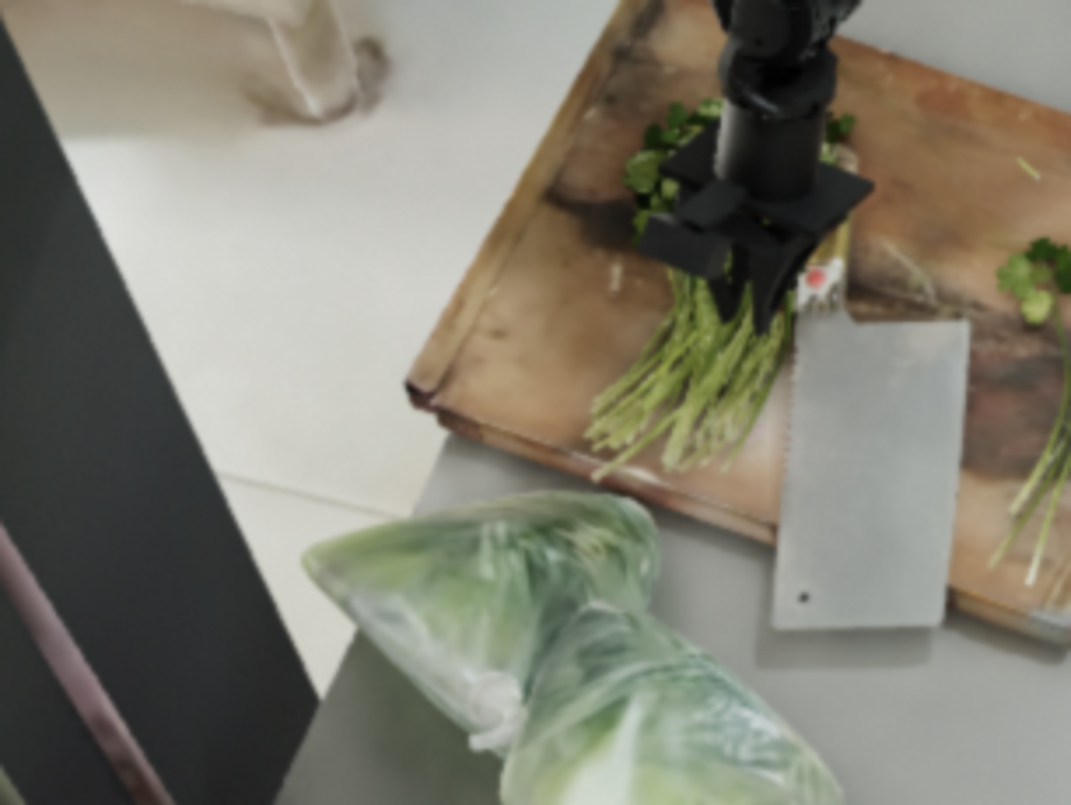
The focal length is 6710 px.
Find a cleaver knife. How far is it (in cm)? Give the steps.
Location: (897, 432)
Opposite edges: (791, 418), (961, 431)
Size in pixels = sqrt((961 - 791)^2 + (431 - 418)^2) = 170 px
Actual size: about 9.7 cm
Depth = focal length * actual size / size in pixels = 6710 * 9.7 / 170 = 382.9 cm
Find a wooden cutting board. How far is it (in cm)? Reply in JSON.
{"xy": [904, 239], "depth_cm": 381.6}
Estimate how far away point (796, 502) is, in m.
3.736
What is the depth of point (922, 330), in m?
3.776
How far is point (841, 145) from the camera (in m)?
3.855
